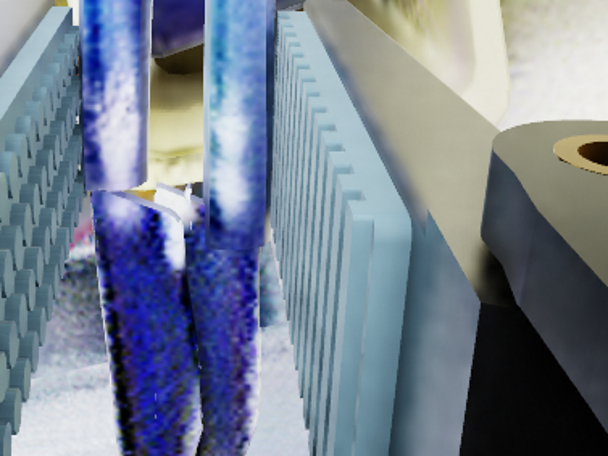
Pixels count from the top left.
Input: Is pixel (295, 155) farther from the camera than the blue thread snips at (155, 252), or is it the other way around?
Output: The blue thread snips at (155, 252).
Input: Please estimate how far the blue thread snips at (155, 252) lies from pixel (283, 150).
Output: 2.2 centimeters.
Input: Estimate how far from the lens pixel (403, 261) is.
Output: 5.4 centimeters.
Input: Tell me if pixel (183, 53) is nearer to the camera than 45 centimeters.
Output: Yes.
